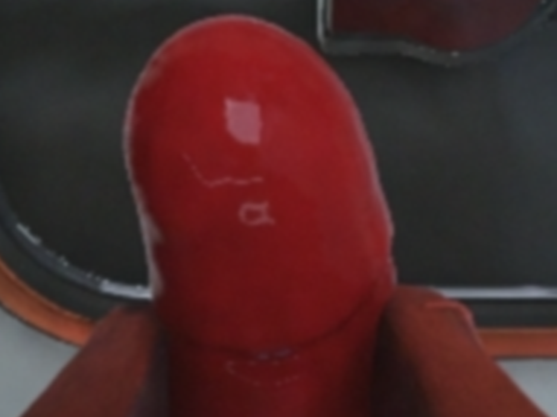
Input: Guess how far the point at (196, 313) is from the lens.
1. 10.7cm 2. 16.3cm
Output: 1
Input: how far away is the point at (80, 316) from the point at (395, 301)
1. 18.0cm 2. 9.4cm
Output: 2
Input: Tell me the distance between the camera and the point at (191, 103).
1. 5.3cm 2. 2.9cm 3. 9.8cm
Output: 3
Input: Work out how far the point at (395, 301) is from the camera's viewpoint.
1. 23.3cm 2. 11.2cm
Output: 2
Input: Along the viewing direction, how far away is the point at (450, 328)?
1. 50.7cm 2. 23.1cm 3. 10.5cm
Output: 3
Input: Find the distance between the point at (243, 342) and the camera.
1. 5.8cm 2. 10.6cm
Output: 2
